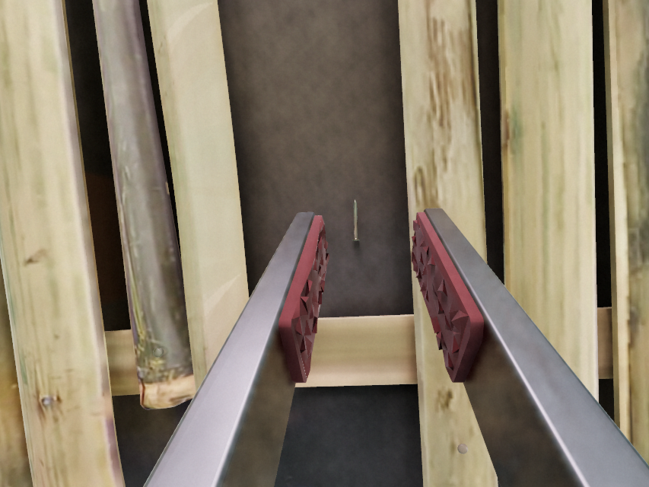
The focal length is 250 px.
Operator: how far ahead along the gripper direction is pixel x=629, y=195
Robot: 3.0 centimetres
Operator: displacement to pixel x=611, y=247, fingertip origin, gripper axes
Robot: 10.2 centimetres to the right / 1.7 centimetres down / 2.4 centimetres forward
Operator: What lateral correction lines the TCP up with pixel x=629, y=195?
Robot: 10.3 centimetres to the right
